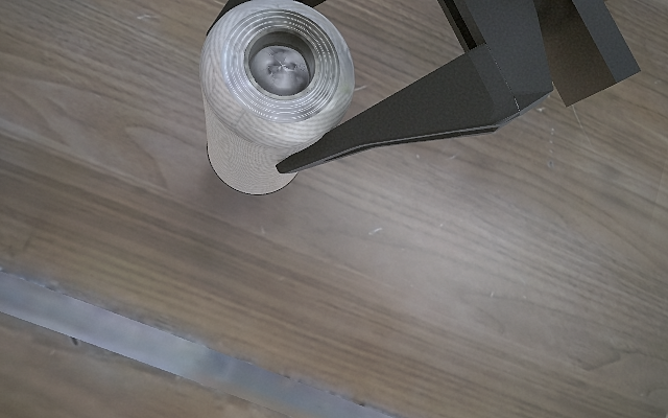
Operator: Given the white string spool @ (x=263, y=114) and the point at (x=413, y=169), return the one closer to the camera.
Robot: the white string spool @ (x=263, y=114)
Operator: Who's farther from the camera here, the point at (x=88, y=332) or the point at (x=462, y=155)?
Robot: the point at (x=462, y=155)
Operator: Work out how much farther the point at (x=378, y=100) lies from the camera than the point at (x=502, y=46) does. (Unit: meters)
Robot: 0.192 meters
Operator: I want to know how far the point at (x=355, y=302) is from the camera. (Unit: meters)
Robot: 0.300 meters
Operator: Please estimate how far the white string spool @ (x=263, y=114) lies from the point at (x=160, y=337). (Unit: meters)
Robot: 0.169 meters
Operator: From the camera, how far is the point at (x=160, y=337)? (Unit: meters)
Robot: 0.273 meters
